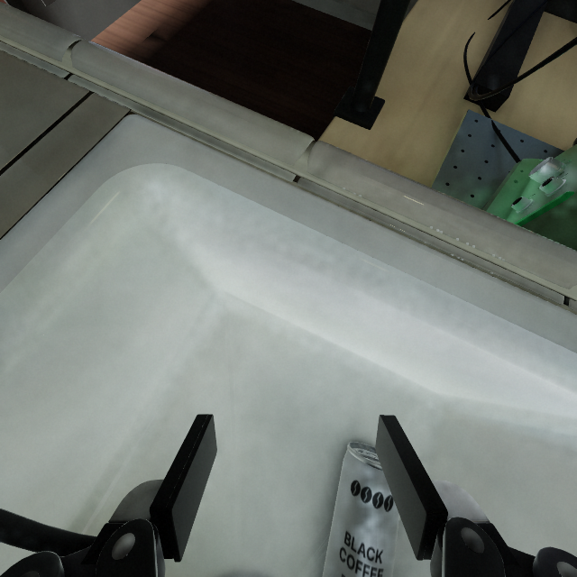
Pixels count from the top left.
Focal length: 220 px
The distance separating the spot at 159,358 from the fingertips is 6.9 inches.
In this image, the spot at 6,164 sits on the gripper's left.
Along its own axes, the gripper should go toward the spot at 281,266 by 0.3 inches left and 2.7 inches up.
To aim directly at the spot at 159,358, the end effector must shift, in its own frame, down.
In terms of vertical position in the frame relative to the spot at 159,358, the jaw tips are further down.
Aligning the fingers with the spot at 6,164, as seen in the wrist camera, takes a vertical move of 4.9 inches up.
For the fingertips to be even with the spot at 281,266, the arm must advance 1.6 inches.
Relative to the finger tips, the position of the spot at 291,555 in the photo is lower.
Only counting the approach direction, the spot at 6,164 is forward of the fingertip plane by 1.5 inches.
